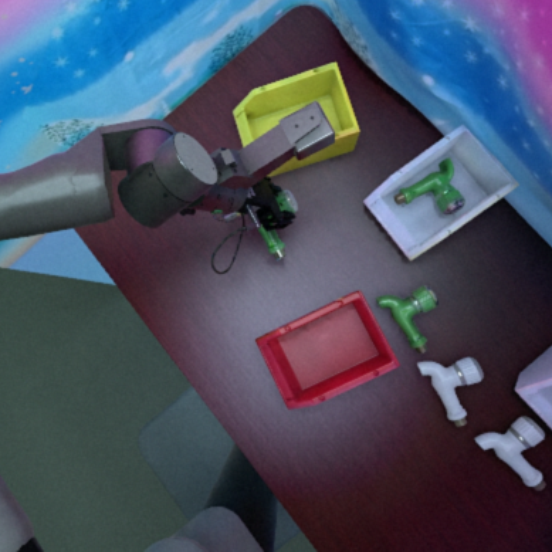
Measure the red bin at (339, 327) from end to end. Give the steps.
Physical size: about 18.4 cm
Opposite edges: (272, 378), (380, 327)
Apparent size = sqrt((380 - 272)^2 + (378 - 327)^2) = 119 px
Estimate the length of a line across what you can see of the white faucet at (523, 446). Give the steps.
Physical size: about 7.4 cm
Opposite edges: (508, 464), (540, 427)
Apparent size = sqrt((540 - 508)^2 + (464 - 427)^2) = 49 px
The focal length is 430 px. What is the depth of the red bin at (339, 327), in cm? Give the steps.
Distance = focal length * physical size / apparent size = 430 * 18.4 / 119 = 66.5 cm
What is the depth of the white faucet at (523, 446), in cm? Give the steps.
Distance = focal length * physical size / apparent size = 430 * 7.4 / 49 = 64.9 cm
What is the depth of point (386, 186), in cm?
66.2
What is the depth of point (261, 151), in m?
0.475
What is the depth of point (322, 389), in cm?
65.7
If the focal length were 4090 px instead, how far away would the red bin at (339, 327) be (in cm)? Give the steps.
Distance = focal length * physical size / apparent size = 4090 * 18.4 / 119 = 632.4 cm
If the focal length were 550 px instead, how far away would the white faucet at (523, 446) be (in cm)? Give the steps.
Distance = focal length * physical size / apparent size = 550 * 7.4 / 49 = 83.1 cm
